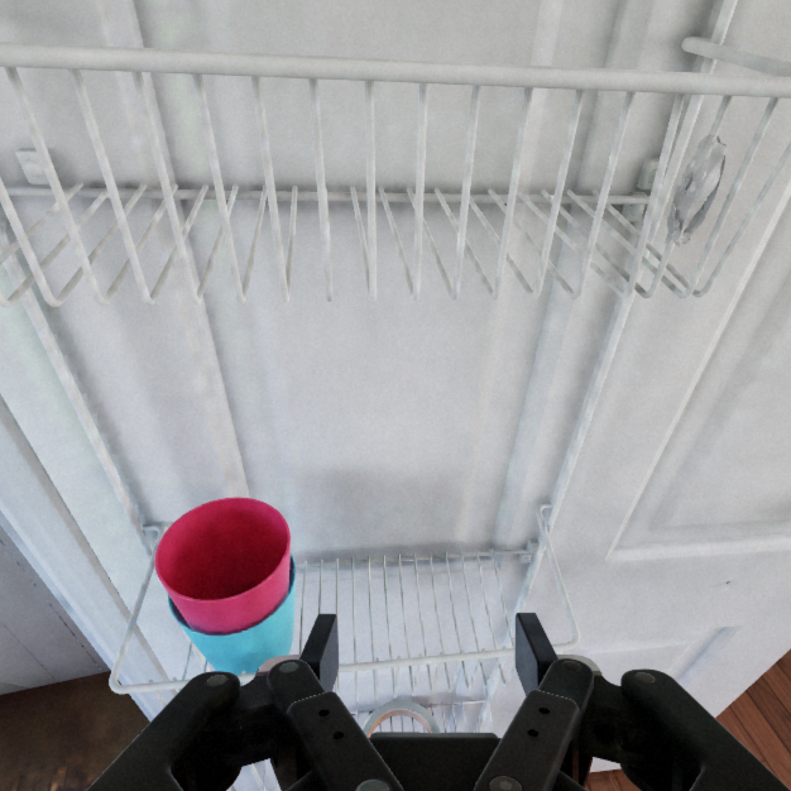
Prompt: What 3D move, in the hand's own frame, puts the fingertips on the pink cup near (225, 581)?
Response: Left: 0.139 m; down: 0.045 m; forward: 0.171 m.

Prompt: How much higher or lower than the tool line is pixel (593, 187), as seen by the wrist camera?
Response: Up: 0.194 m.

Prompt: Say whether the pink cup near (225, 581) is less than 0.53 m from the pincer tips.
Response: Yep.

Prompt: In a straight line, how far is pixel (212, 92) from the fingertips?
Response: 0.242 m.

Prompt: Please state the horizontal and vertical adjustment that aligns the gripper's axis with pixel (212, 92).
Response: Left: 0.092 m; up: 0.220 m.

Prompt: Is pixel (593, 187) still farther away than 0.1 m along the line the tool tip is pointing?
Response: Nope.

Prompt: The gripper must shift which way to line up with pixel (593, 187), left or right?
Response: Right.

